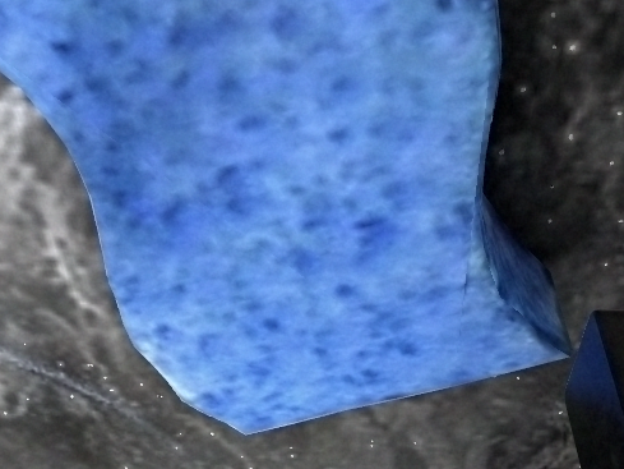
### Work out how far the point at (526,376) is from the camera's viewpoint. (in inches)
Roughly 8.8 inches.

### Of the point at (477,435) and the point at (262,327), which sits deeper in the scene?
The point at (477,435).

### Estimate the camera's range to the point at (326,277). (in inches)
Roughly 6.4 inches.

